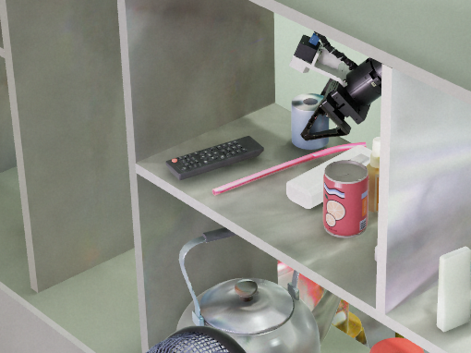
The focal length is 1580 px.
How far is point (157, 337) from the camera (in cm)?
256.1
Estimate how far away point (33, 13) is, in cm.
253.1
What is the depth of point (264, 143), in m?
2.43
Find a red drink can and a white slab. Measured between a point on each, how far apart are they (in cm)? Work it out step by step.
Red drink can: pixel (353, 200), depth ≈ 217.3 cm
White slab: pixel (460, 279), depth ≈ 199.7 cm
Offset in the image plane ≈ 16.7 cm
Depth offset = 217.3 - 199.7 = 17.6 cm
Distance = √(offset in the image plane² + depth offset²) = √(16.7² + 17.6²) = 24.3 cm
